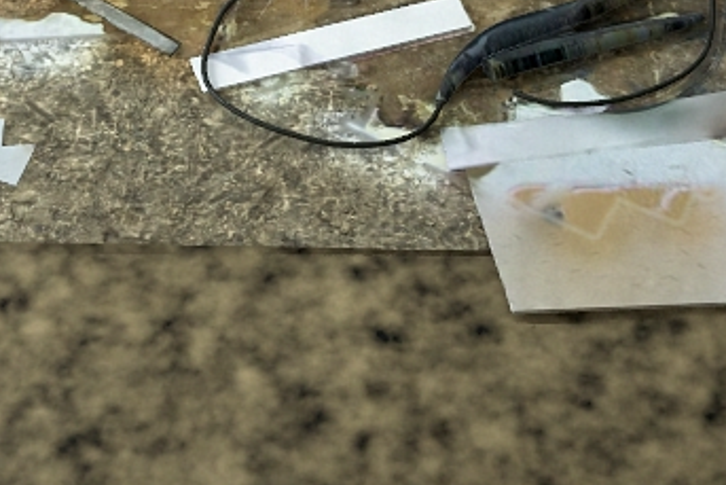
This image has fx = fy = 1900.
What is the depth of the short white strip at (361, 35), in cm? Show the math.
True size ≈ 28.2 cm
Edges: (207, 73), (464, 10)
Size in the image = sqrt((464 - 207)^2 + (73 - 10)^2) = 265 px
Distance = focal length * true size / size in the image = 1900 * 28.2 / 265 = 202.2 cm
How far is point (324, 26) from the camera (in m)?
2.006
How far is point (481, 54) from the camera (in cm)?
195.6
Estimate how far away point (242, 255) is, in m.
1.809
